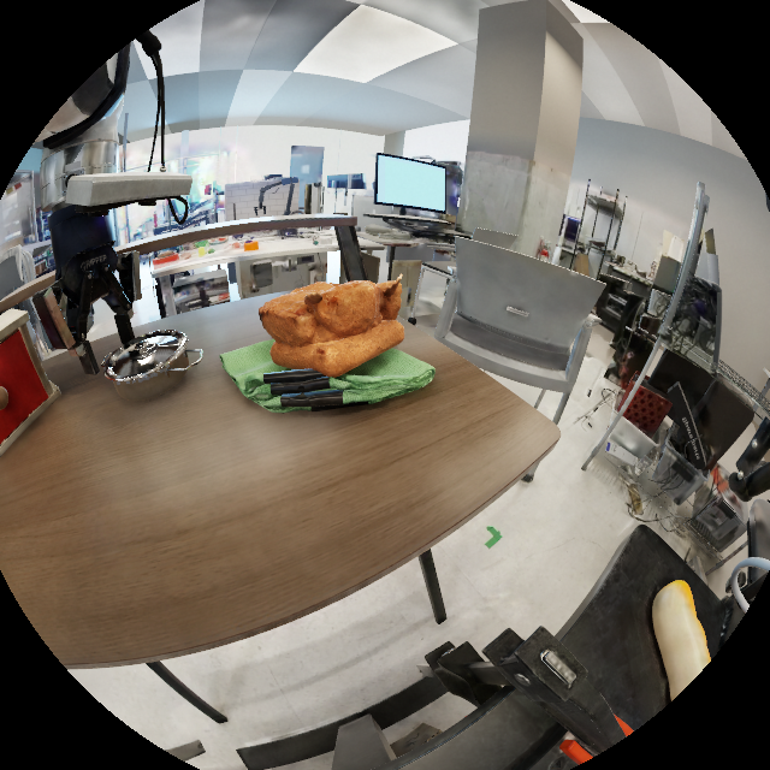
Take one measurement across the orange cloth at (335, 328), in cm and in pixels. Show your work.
Real span ~ 11.8 cm
Opposite edges: (269, 334), (400, 323)
Span in pixels = sqrt((400 - 269)**2 + (334 - 323)**2) = 131 px
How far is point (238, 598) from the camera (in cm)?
10.9
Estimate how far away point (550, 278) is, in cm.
67.8
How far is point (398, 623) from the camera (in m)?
0.607
